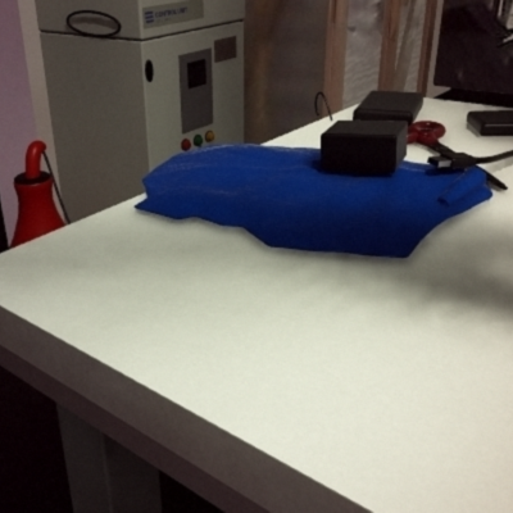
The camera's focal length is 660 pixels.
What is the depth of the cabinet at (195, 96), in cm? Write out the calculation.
Actual size ≈ 19.4 cm
Edge pixels: (194, 51), (197, 128)
Apparent size = √((197 - 194)² + (128 - 51)²) = 77 px
Distance = focal length × actual size / apparent size = 660 × 19.4 / 77 = 166.3 cm
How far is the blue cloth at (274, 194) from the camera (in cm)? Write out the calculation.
Actual size ≈ 24.1 cm
Edge pixels: (142, 181), (457, 214)
Apparent size = √((457 - 142)² + (214 - 181)²) = 317 px
Distance = focal length × actual size / apparent size = 660 × 24.1 / 317 = 50.2 cm
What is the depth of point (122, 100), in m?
1.612
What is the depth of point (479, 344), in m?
0.325
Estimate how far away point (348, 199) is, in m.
0.482
